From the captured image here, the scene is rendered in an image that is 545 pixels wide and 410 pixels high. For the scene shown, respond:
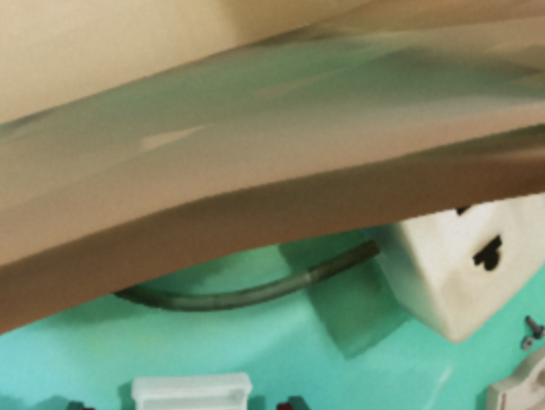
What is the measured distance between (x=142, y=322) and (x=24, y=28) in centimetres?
7.7

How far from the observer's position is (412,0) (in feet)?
0.309

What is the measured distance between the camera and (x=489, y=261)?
0.322ft

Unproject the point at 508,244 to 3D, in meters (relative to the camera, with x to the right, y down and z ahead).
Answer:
(0.056, 0.011, 0.099)

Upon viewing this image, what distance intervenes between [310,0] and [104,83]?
2.10 inches

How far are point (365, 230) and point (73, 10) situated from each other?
0.088 metres

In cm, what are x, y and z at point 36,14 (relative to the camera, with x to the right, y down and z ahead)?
(-5.3, -4.3, 8.7)

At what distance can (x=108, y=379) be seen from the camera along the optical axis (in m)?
0.108

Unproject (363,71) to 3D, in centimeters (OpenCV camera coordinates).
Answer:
(1.4, -1.8, 6.3)

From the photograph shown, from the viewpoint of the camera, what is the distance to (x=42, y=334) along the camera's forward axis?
0.335ft

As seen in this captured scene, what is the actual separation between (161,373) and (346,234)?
5.9cm

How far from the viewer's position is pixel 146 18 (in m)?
0.094

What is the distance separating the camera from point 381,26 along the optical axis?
0.279ft

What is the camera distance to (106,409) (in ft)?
0.358

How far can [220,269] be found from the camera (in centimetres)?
11.0

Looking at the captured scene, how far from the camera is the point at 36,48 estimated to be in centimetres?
8.8
